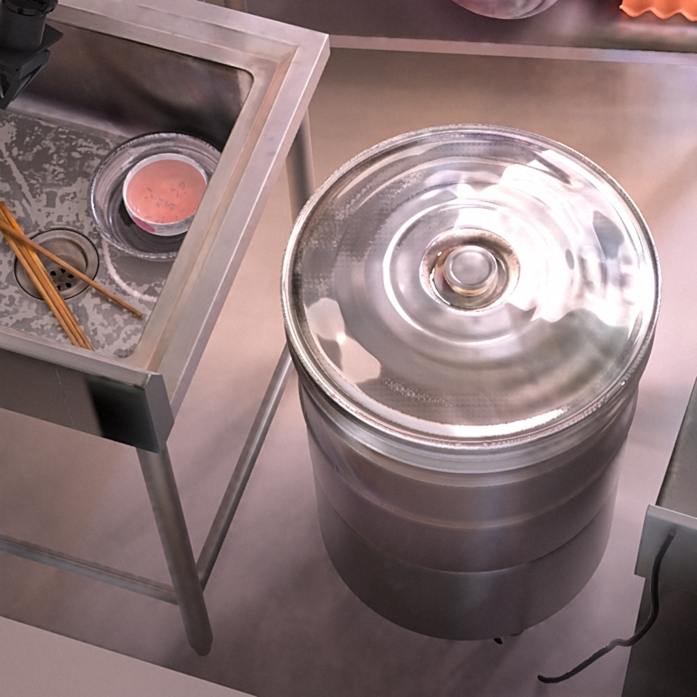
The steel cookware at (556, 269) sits 2.63 m from the camera.
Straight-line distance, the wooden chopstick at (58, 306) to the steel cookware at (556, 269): 0.69 m.
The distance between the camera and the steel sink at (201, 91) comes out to 2.87 m.
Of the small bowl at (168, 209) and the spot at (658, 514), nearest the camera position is the spot at (658, 514).
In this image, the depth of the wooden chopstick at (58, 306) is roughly 2.88 m.
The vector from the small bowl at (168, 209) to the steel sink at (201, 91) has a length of 0.18 m.
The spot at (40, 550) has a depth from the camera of 3.12 m.
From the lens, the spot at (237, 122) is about 2.76 m away.
